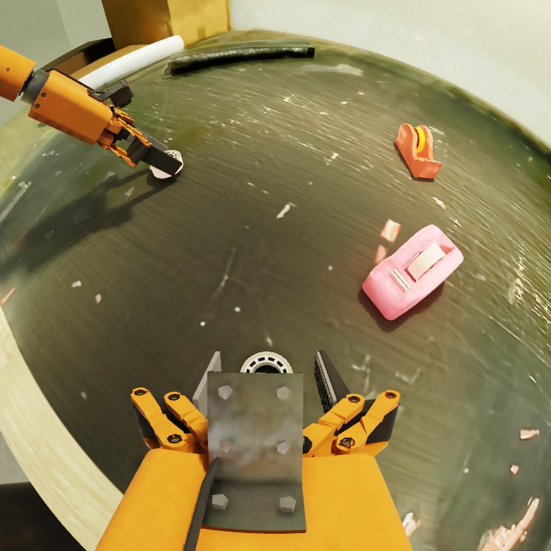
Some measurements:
the pink tape dispenser at (387, 285) depth estimate: 22.9 cm
the orange tape dispenser at (415, 163) or the white tape roll at (252, 362) farther away: the orange tape dispenser
the long white cylinder at (122, 65) depth (from camera): 54.9 cm
deeper of point (400, 464) and point (207, 208): point (207, 208)
point (351, 524) depth: 4.8 cm
depth to point (412, 498): 16.4 cm
